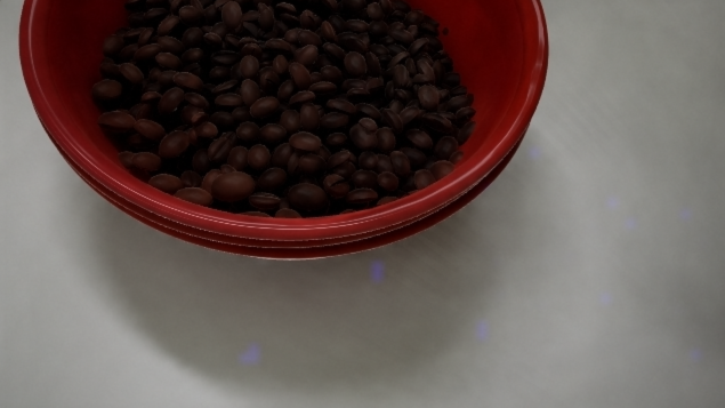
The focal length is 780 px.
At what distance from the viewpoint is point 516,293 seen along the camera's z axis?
27.7 centimetres

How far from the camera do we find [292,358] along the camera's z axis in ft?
0.843

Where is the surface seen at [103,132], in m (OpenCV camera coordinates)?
(-0.084, -0.023, 0.253)

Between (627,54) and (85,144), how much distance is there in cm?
23.8

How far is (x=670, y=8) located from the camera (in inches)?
14.28

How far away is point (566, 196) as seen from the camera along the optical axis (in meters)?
0.301

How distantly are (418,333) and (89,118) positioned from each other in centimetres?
12.8

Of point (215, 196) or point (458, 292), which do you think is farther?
point (458, 292)

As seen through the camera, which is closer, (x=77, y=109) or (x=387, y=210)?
(x=387, y=210)

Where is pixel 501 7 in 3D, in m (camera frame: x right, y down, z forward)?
(0.048, -0.067, 0.267)

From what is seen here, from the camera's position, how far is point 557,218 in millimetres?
295

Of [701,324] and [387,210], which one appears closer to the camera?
[387,210]

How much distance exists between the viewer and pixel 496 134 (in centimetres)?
22.7

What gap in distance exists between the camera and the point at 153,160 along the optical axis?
0.810 ft

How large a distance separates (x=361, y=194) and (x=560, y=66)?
0.450 feet

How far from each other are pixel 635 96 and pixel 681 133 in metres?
0.024

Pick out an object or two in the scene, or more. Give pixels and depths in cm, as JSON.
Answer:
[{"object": "red bowl", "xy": [496, 44], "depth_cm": 27.1}, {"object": "coffee bean", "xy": [220, 185], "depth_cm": 24.1}]

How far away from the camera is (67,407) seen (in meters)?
0.242
